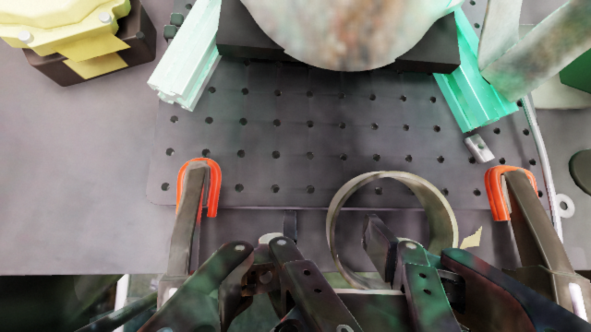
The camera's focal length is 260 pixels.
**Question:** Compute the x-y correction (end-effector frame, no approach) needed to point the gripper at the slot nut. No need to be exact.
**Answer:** right: 5in, up: 2in

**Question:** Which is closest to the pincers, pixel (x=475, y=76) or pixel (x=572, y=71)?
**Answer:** pixel (x=475, y=76)

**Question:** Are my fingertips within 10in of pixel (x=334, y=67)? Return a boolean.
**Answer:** true

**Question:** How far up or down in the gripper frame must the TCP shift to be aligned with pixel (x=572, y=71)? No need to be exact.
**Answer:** up: 4in

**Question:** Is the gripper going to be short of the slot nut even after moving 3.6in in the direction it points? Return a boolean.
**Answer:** false

